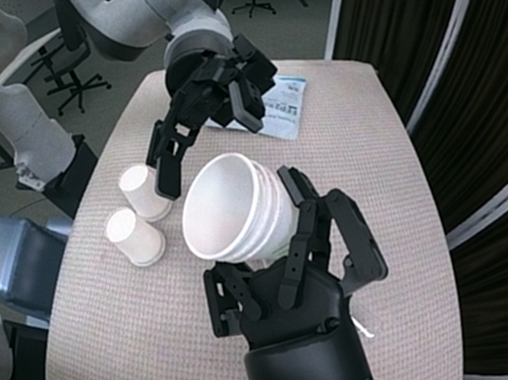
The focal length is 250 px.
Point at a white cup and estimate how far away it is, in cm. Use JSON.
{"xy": [220, 226], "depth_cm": 19.8}
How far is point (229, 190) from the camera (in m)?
0.199
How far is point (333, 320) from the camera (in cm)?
11.9
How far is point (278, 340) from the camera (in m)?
0.134
